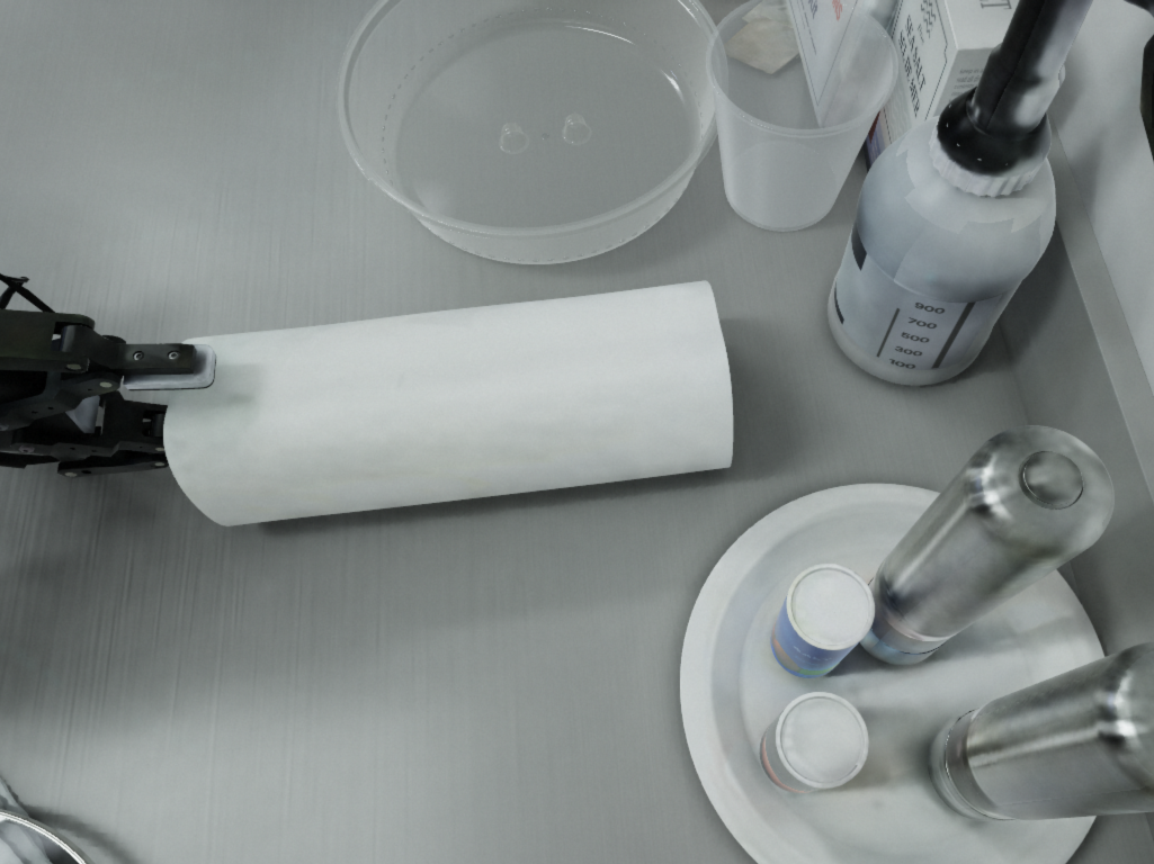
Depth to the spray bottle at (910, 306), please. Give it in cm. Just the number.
47.9
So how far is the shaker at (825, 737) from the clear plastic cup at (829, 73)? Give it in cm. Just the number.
41.6
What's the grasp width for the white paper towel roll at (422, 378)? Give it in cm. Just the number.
10.3
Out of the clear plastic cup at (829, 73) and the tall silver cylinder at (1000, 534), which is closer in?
tall silver cylinder
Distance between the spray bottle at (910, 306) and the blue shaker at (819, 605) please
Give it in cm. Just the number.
17.7
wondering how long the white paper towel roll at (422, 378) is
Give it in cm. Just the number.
28.2
